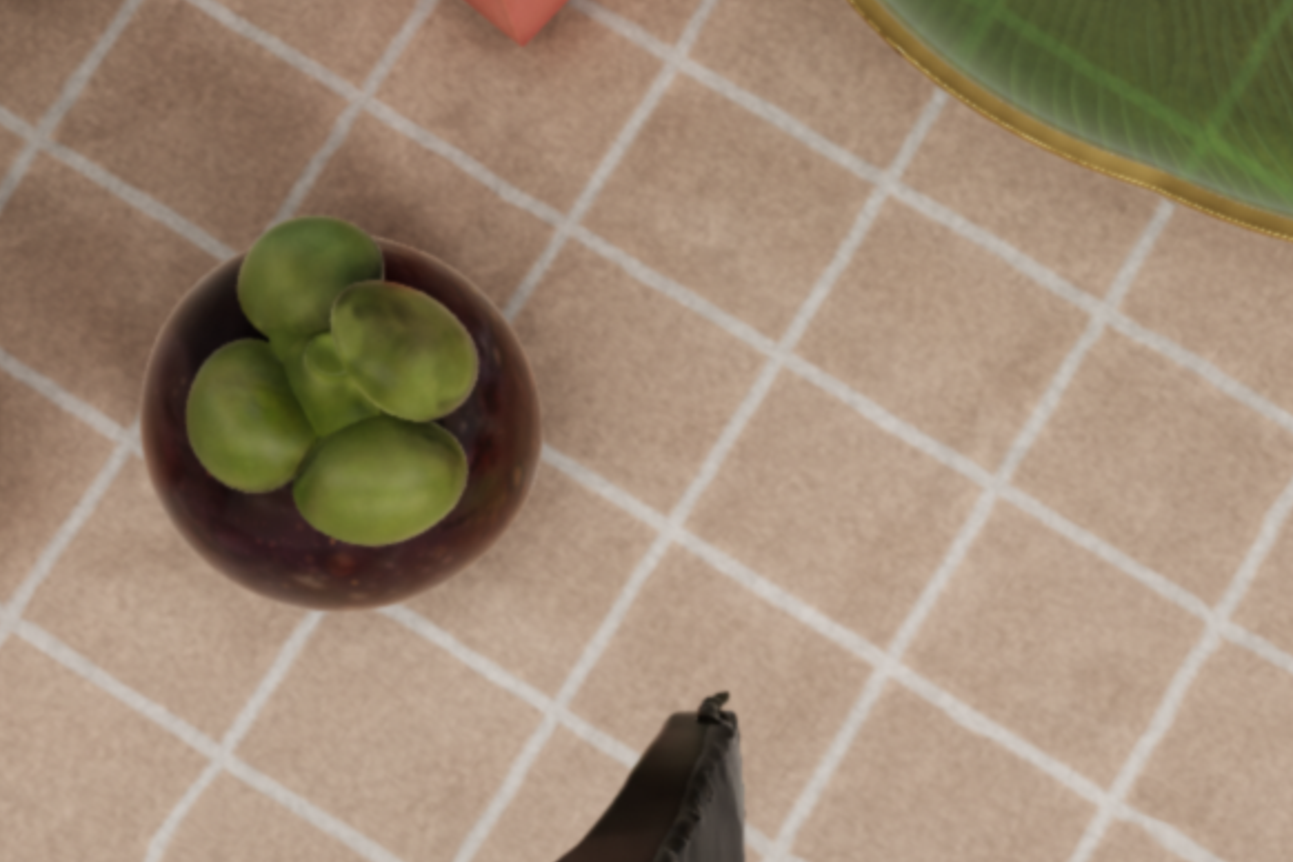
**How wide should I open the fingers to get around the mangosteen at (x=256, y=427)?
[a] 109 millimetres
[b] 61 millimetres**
[b]

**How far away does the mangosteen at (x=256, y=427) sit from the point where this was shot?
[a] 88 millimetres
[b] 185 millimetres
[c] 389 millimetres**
[b]

